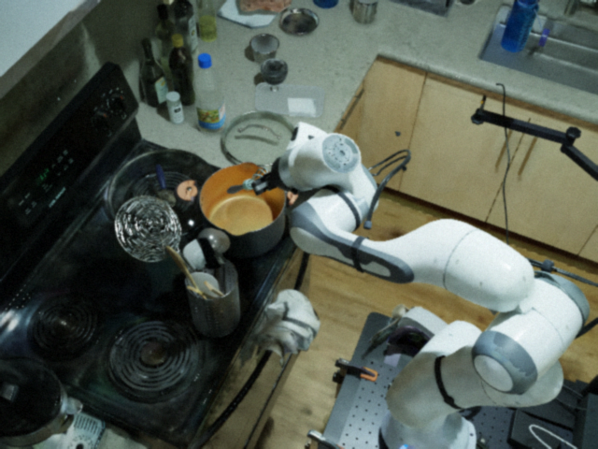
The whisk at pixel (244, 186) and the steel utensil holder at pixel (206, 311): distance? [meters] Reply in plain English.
Straight-line distance, the whisk at pixel (244, 186) to the steel utensil holder at pixel (206, 311): 0.30 m.

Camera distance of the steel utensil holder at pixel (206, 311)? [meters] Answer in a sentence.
The camera sees the steel utensil holder at pixel (206, 311) at a depth of 1.56 m.

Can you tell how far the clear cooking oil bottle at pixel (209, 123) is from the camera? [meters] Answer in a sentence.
The distance from the camera to the clear cooking oil bottle at pixel (209, 123) is 2.06 m.

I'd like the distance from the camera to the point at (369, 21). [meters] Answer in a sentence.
In camera coordinates, the point at (369, 21) has a depth of 2.43 m.

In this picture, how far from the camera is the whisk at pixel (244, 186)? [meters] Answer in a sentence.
From the viewpoint of this photo, the whisk at pixel (244, 186) is 1.54 m away.

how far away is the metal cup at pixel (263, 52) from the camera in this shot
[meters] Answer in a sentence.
The photo places the metal cup at pixel (263, 52) at a depth of 2.23 m.

